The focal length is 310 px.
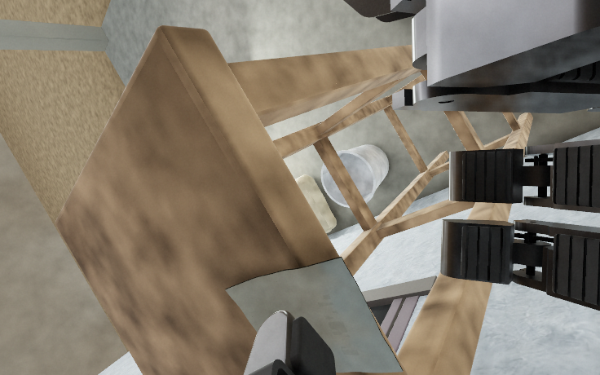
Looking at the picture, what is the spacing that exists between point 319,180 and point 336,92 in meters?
1.646

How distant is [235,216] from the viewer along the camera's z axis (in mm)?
148

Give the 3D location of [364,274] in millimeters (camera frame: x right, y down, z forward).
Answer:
(218, 292, 1041)

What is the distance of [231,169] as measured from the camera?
0.139m

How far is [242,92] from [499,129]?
1.451 metres

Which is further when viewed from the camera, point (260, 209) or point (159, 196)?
point (159, 196)

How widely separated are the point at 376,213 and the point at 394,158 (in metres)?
0.345

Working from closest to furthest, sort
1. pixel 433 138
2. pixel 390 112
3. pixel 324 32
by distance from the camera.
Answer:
pixel 390 112
pixel 433 138
pixel 324 32

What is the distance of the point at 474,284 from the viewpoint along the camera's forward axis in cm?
27.6

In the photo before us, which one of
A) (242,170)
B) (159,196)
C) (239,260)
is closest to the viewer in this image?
(242,170)

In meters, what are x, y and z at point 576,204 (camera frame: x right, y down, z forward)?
(0.096, 0.006, 0.106)

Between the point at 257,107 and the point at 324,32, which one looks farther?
the point at 324,32

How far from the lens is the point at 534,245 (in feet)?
0.387

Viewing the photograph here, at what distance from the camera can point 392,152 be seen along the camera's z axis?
158.5cm

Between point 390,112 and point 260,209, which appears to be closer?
point 260,209

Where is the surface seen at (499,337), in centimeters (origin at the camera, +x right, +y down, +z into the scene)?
(31.5, 23.8, 48.9)

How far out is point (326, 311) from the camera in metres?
0.132

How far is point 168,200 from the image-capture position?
17.7 centimetres

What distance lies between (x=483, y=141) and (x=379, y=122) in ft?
1.562

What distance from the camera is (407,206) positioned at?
2.760 feet

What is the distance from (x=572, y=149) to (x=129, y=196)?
228 millimetres

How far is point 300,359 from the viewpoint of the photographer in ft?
0.260

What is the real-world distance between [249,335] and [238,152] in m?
0.107
